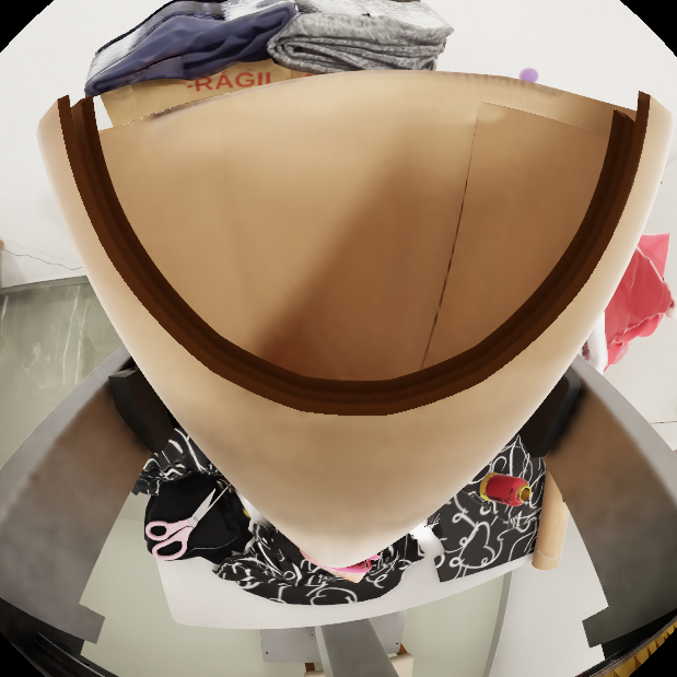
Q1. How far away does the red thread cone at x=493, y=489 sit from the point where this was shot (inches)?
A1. Roughly 18.5 in

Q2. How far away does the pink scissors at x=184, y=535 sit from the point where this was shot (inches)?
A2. Roughly 14.1 in

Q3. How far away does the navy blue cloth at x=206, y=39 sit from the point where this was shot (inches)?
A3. Roughly 7.2 in

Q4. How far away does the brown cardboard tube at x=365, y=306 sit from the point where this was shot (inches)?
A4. Roughly 4.2 in

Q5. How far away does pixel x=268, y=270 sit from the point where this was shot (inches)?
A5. Roughly 3.4 in

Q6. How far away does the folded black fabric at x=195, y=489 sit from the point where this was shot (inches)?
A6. Roughly 15.4 in

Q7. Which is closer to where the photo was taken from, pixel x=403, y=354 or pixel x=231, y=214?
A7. Pixel x=231, y=214

